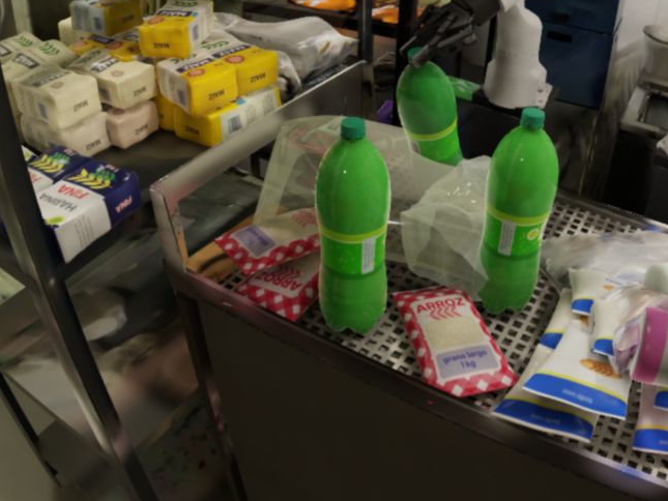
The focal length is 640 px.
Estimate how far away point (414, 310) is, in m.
0.961
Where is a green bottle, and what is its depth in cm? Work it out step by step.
Position in the image: (425, 102)
Edges: (399, 118), (456, 110)
Size in the image = √((456 - 399)² + (118 - 110)²) = 58 px
True size ≈ 10.0 cm
Distance = focal length × true size / size in the image = 640 × 10.0 / 58 = 110.3 cm
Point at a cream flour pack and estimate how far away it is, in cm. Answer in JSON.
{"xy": [128, 85], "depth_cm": 104.2}
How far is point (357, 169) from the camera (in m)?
0.795
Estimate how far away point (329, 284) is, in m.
0.900
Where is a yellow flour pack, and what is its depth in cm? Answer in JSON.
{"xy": [191, 23], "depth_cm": 108.2}
